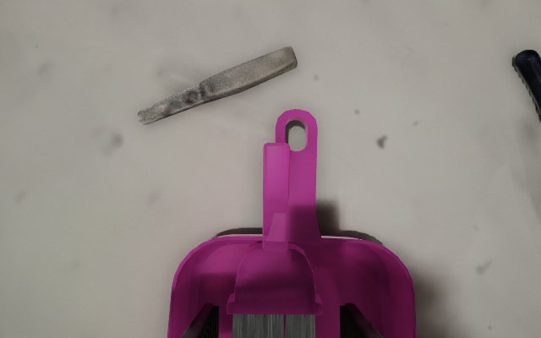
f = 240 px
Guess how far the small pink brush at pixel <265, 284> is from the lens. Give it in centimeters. 12.9cm
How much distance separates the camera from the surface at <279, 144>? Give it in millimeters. 123mm
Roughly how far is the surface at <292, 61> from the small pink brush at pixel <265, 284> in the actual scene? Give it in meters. 0.132m
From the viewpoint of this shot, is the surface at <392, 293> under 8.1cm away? No
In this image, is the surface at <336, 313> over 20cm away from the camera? No
